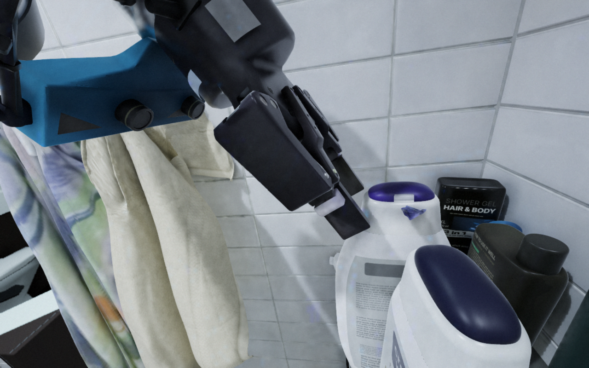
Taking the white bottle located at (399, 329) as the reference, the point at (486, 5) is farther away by 0.12 meters.
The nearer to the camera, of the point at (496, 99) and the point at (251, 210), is the point at (496, 99).
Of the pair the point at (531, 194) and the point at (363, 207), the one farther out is the point at (531, 194).
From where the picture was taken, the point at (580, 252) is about 0.20 meters away.
